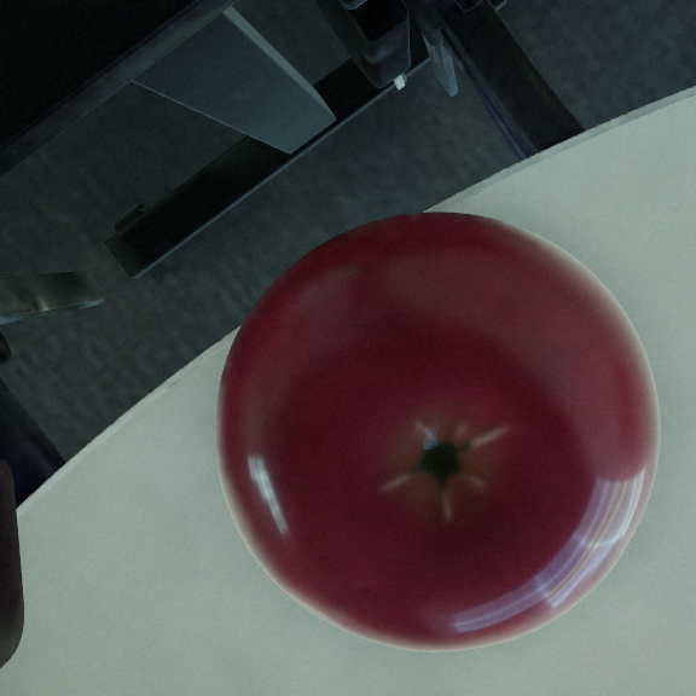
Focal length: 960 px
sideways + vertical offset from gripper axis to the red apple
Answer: Right: 1.0 centimeters, up: 1.3 centimeters.
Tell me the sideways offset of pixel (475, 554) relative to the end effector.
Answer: Right: 0.9 centimeters.
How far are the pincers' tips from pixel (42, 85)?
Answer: 20.9 centimeters.
